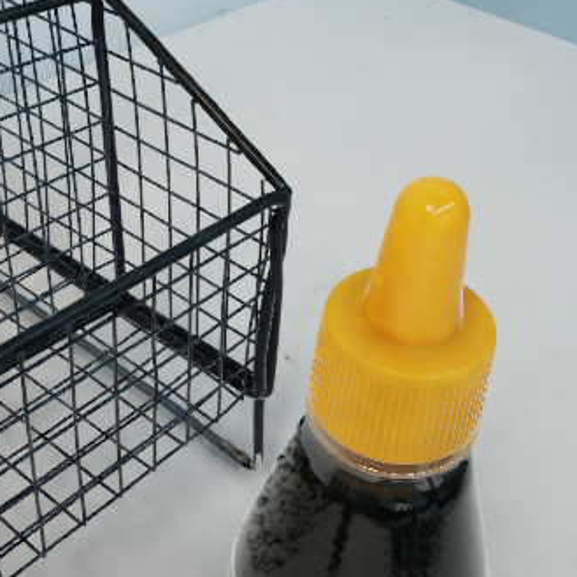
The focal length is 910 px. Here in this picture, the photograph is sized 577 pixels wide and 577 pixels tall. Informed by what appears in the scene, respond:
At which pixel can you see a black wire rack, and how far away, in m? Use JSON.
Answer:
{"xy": [46, 328], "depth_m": 0.192}

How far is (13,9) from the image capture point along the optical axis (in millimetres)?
235

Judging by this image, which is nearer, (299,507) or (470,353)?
(470,353)

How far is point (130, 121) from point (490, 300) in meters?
0.227

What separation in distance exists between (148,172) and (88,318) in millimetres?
176

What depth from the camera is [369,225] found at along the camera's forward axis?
44.6cm

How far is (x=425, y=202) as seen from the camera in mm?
134

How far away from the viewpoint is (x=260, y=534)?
181 millimetres

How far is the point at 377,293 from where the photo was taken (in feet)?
0.477

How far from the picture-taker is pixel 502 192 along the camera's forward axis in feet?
1.574

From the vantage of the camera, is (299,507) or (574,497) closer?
(299,507)

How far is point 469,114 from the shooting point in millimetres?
546

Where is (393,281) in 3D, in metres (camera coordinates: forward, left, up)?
(0.142, -0.016, 0.001)

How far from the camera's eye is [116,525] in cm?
30.2

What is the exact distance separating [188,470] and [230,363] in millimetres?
48

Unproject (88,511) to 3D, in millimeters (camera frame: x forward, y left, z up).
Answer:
(306, 66, -73)

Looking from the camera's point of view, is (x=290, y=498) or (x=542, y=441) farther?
(x=542, y=441)

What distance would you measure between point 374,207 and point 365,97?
0.121 m
